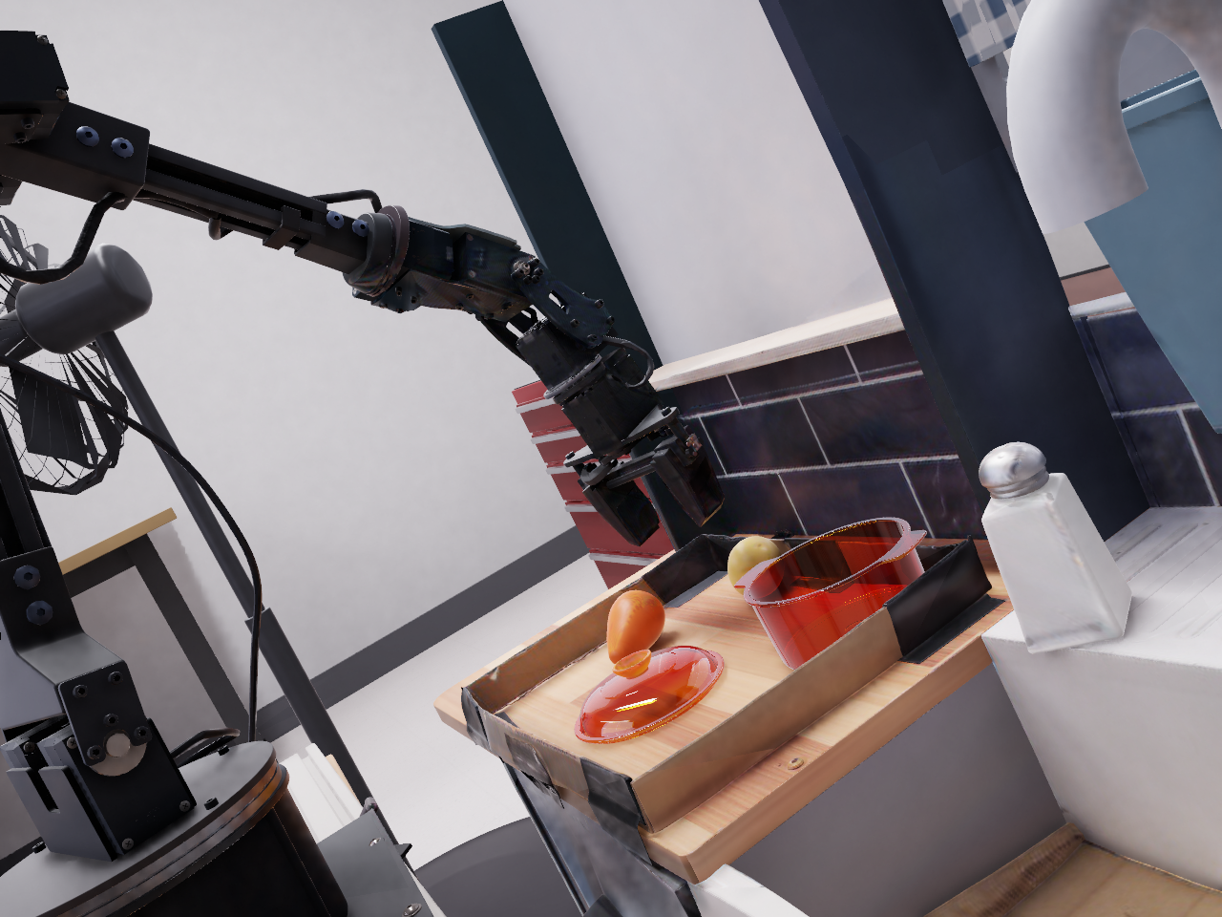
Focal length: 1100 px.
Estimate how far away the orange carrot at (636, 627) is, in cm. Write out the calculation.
True span ≈ 3.3 cm
Endpoints: (607, 627), (663, 627)
Span in the image = 663 − 607 = 56 px
Distance from the camera = focal length × true span / span in the image = 1100 × 3.3 / 56 = 64.8 cm
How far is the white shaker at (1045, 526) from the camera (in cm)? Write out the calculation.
True span ≈ 8.1 cm
Endpoints: (1015, 442), (1088, 643)
Span in the image = √((1088 − 1015)² + (643 − 442)²) = 214 px
Distance from the camera = focal length × true span / span in the image = 1100 × 8.1 / 214 = 41.6 cm
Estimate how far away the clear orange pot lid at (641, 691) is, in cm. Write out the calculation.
True span ≈ 8.4 cm
Endpoints: (574, 725), (718, 653)
Span in the image = √((718 − 574)² + (725 − 653)²) = 161 px
Distance from the camera = focal length × true span / span in the image = 1100 × 8.4 / 161 = 57.4 cm
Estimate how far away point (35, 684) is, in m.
0.388
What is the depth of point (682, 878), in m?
0.429
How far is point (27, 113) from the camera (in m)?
0.416
